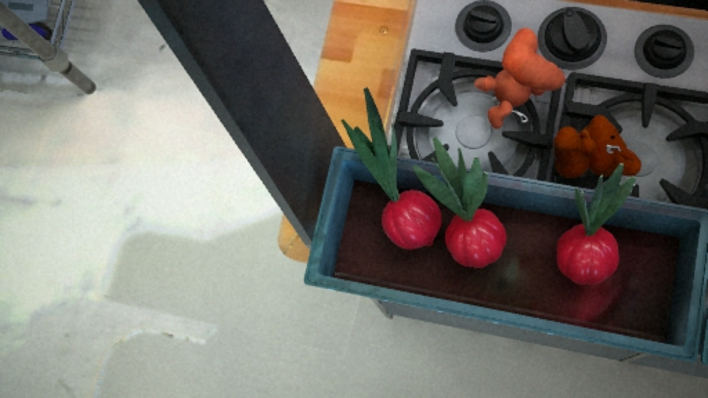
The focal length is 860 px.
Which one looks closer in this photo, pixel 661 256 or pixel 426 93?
pixel 661 256

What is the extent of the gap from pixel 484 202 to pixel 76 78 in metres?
0.979

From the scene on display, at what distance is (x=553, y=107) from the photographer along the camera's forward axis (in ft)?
2.437

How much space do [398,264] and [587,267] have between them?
13.2cm

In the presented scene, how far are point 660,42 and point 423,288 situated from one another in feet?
1.029

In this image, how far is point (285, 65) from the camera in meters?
0.487

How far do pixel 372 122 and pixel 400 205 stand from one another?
68 millimetres

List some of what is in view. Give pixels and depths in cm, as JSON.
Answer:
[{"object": "stove knob", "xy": [573, 43], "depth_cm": 74.5}, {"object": "toy radish", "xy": [587, 261], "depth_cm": 56.5}, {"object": "orange red toy", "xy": [593, 151], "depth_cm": 67.9}, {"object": "salmon pink toy", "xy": [528, 80], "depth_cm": 69.8}, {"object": "teal planter box", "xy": [339, 191], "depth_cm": 61.1}, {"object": "red radish", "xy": [470, 224], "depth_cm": 58.0}]

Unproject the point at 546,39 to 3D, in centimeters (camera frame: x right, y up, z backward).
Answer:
(17.1, 14.2, -76.2)

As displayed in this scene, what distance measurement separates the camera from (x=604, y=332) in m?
0.555

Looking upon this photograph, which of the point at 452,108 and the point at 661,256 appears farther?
the point at 452,108

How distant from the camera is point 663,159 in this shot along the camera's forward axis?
2.374 feet

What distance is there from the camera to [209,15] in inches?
14.26

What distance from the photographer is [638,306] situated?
591 millimetres

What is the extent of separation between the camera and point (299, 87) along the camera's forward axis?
52.5 cm

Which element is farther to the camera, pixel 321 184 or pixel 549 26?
pixel 549 26

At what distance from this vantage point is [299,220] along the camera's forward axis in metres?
0.587

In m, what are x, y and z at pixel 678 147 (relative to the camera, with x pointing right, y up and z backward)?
(0.275, 0.044, -0.727)
